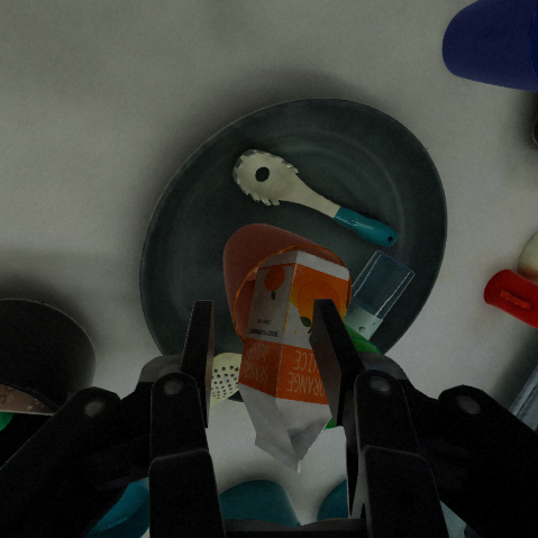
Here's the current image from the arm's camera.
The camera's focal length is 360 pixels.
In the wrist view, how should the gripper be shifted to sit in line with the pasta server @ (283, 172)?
Right by 2.6 cm; up by 2.1 cm.

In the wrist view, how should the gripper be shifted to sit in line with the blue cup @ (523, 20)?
Right by 15.9 cm; up by 11.8 cm.

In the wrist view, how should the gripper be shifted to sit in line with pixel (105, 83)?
Left by 9.3 cm; up by 8.4 cm.

